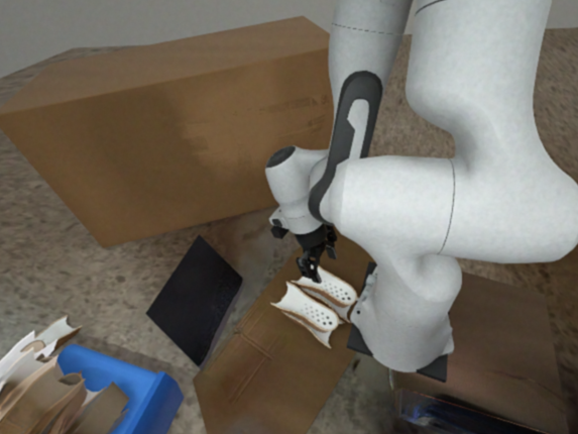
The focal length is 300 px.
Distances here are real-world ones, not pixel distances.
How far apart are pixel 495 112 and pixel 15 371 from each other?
877 millimetres

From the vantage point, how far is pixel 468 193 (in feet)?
0.94

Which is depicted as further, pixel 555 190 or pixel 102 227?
pixel 102 227

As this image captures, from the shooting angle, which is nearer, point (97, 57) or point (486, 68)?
point (486, 68)

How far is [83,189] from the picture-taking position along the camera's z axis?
0.94 m

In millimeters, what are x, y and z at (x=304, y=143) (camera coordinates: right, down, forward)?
(52, -252, 1017)

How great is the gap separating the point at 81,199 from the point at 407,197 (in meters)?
1.03

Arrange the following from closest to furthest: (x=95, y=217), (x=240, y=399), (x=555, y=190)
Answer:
1. (x=555, y=190)
2. (x=240, y=399)
3. (x=95, y=217)

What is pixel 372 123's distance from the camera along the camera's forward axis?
444 millimetres

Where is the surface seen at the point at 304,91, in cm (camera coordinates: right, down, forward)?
(4.6, -38.1, 89.2)

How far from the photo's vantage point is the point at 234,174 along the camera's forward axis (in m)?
1.03

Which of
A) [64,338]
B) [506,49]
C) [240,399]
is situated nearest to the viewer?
[506,49]

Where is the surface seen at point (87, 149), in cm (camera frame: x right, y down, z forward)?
(-58.6, -19.5, 85.7)

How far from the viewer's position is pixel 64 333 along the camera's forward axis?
86.6 cm

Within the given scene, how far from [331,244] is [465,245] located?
46.3cm

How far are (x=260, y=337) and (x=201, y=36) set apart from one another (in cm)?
105.9

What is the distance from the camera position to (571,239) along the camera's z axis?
276 mm

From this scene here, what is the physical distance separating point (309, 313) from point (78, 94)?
0.84 metres

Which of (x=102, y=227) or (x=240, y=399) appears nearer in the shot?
(x=240, y=399)

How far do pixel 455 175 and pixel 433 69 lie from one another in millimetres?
104

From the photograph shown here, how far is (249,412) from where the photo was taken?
0.69 metres

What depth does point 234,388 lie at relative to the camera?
728 millimetres

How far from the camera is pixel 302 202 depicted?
0.61 m
